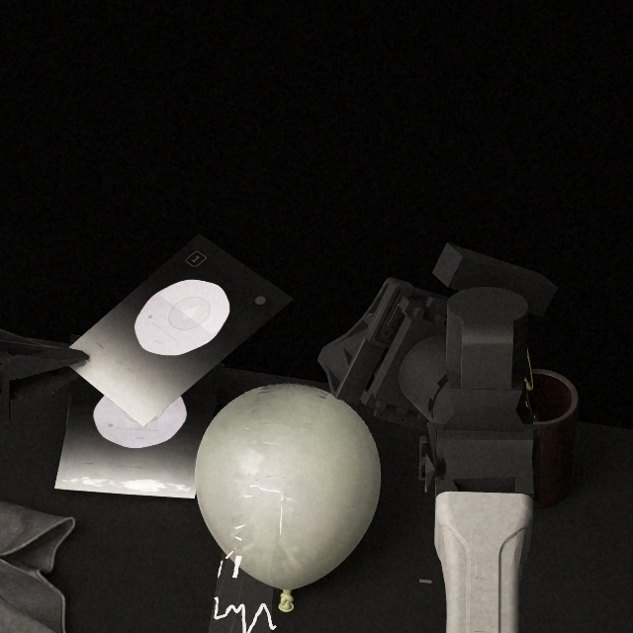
Operator: What's the camera depth reading for the packet seen at (169, 353), in metres? Use a full sentence.
Robot: The z-distance from the camera to the packet seen at (169, 353) is 2.03m.
Operator: Point (624, 508) — depth, in metres? Use a full sentence.
Robot: In camera coordinates, point (624, 508) has a depth of 2.27m.
Operator: Using depth, how far is the packet seen at (169, 353) from the white balloon seen at (343, 506), in metres? Use a full sentence.
Robot: As the crow flies, the packet seen at (169, 353) to the white balloon seen at (343, 506) is 0.22m.
Operator: Where along the depth axis is the white balloon seen at (343, 506), counting from the camera, in metres? Use a full sentence.
Robot: The estimated depth of the white balloon seen at (343, 506) from the camera is 2.13m.
Operator: Depth of point (39, 434) from the viewer, in metres? Use a full sentence.
Robot: The depth of point (39, 434) is 2.35m.
